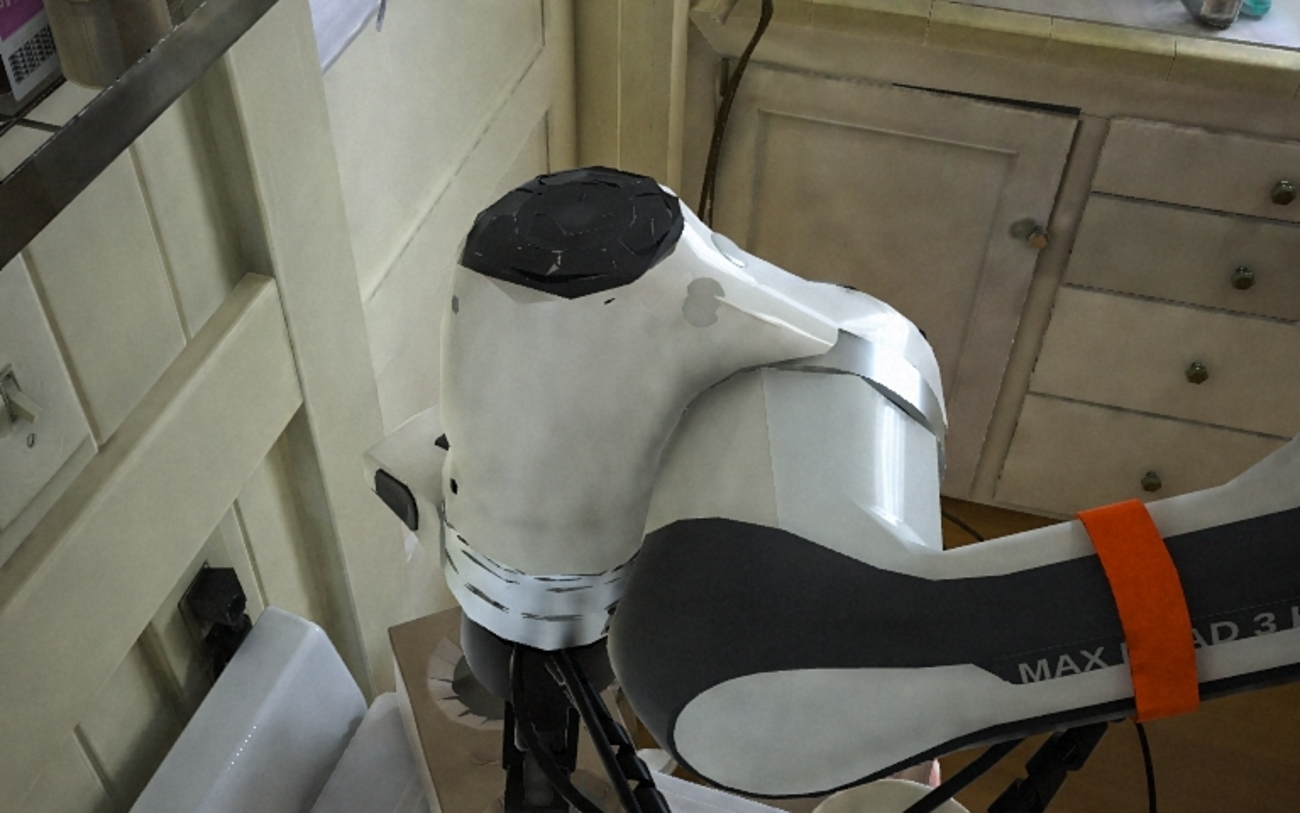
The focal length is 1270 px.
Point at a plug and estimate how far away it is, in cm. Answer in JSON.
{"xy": [215, 602], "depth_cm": 72.0}
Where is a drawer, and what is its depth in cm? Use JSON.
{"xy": [1104, 239], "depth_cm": 178.2}
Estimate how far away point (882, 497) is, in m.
0.38
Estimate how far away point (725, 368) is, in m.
0.41
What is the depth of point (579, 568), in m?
0.46
